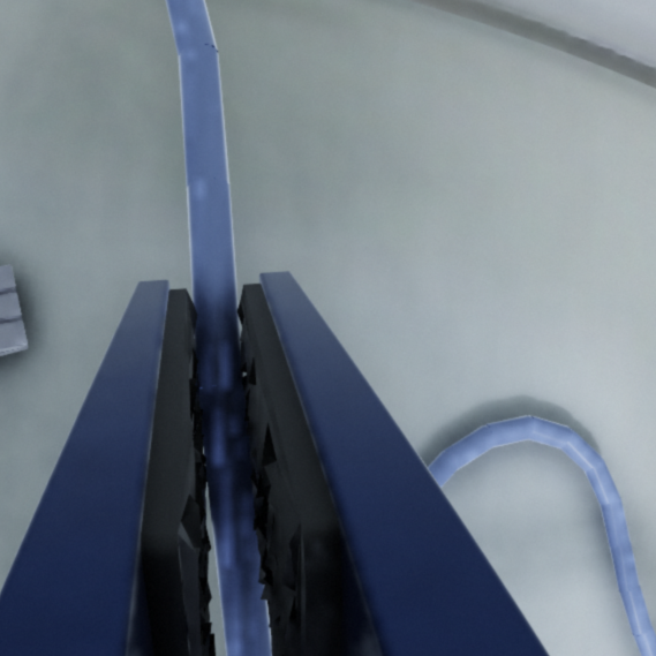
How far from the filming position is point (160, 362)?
6.0cm

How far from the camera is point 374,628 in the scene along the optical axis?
30 millimetres

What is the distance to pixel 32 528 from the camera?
0.116 feet

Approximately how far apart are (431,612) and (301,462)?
16mm

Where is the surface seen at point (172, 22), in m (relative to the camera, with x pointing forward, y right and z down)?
(0.093, -0.020, -0.042)

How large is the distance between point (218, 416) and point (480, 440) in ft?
0.295

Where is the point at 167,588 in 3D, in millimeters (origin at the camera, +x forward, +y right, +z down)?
(37, -8, 14)

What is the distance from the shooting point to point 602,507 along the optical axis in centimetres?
16.3

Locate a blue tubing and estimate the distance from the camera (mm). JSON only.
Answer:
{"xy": [239, 556], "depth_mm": 79}

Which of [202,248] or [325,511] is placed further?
[202,248]

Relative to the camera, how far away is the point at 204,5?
3.71 inches

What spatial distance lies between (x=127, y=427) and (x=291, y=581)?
1.5 cm

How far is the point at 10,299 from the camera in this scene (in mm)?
145

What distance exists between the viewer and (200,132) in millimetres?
88

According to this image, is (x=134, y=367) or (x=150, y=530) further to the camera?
(x=134, y=367)

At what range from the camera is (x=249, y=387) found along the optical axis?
0.075 m
